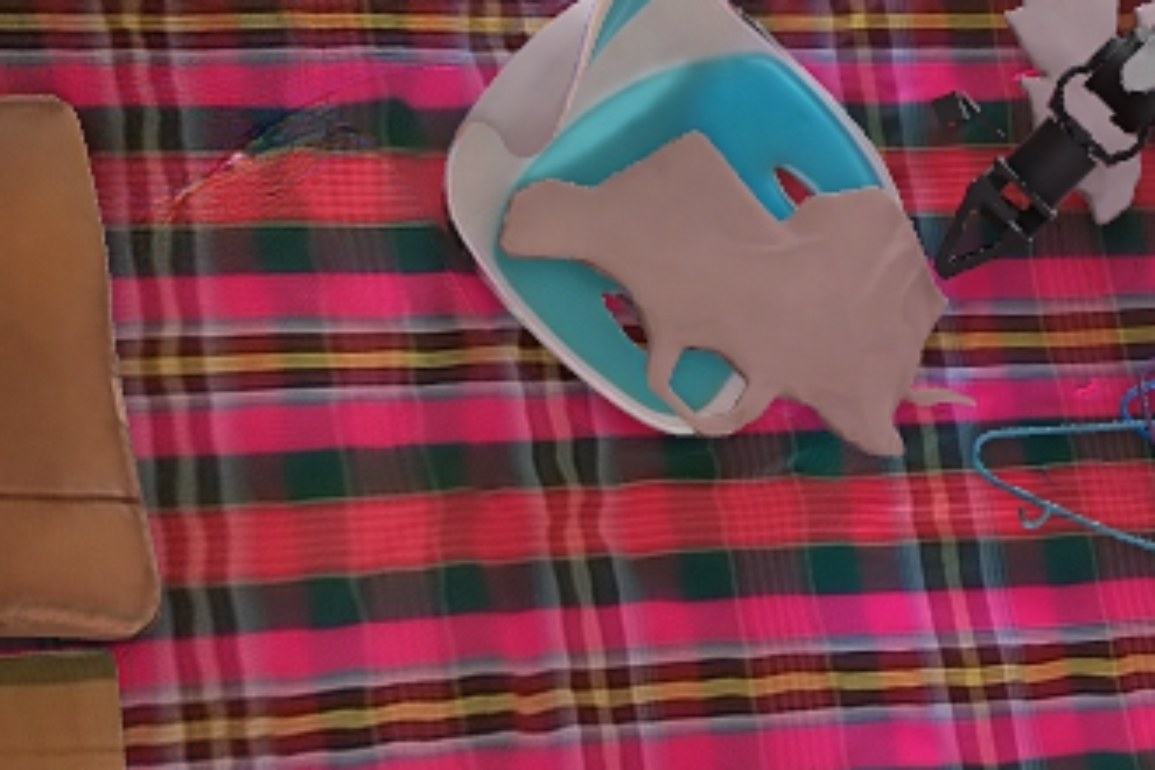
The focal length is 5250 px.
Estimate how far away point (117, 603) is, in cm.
384.8
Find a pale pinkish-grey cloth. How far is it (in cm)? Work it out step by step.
Pixel: (852, 253)
Endpoints: (501, 225), (920, 351)
Size in the image = √((920 - 501)² + (351 - 225)²) = 438 px
Physical size ≈ 36.1 cm
Depth = focal length × physical size / size in the image = 5250 × 36.1 / 438 = 432.7 cm
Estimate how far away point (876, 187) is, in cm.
427.4
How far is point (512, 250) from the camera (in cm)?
413.0
